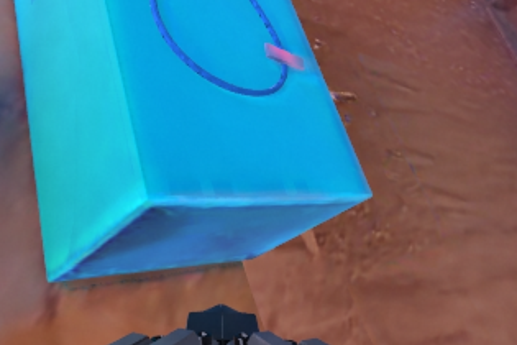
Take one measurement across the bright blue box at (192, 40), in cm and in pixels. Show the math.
True span ≈ 26.2 cm
Endpoints: (21, 61), (301, 28)
Apparent span = √((301 - 21)² + (61 - 28)²) = 282 px
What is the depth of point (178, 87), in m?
0.354
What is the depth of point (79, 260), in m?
0.369
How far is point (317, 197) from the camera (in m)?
0.382
